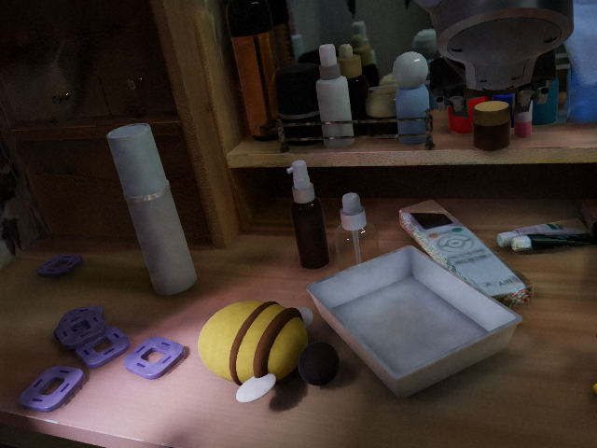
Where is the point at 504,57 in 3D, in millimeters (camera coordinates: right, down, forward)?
(95, -77, 254)

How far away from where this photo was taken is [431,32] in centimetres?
58.8

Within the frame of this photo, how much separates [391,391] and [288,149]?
309 mm

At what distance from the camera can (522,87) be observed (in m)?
0.417

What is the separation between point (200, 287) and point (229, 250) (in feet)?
0.246

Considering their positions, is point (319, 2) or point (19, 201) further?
point (19, 201)

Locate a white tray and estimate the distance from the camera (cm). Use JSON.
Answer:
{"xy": [381, 308], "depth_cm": 49.9}

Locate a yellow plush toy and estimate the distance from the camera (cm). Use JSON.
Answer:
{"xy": [253, 349], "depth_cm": 41.3}

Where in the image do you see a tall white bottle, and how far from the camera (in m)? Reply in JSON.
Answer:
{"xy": [152, 215], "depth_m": 0.535}

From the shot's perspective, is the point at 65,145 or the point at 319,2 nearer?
the point at 319,2

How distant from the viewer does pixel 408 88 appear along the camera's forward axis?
0.555 m

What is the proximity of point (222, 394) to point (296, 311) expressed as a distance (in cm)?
8.8

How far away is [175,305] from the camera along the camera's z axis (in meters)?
0.562

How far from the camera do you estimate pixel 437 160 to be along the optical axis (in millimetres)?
559

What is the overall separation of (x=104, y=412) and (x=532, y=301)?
1.218ft

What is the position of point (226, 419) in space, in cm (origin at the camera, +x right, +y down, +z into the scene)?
(-5.4, 14.7, 41.3)

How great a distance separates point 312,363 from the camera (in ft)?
1.348

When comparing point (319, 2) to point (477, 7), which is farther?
point (319, 2)

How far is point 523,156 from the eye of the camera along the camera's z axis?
0.528 meters

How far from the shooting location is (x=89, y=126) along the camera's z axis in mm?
637
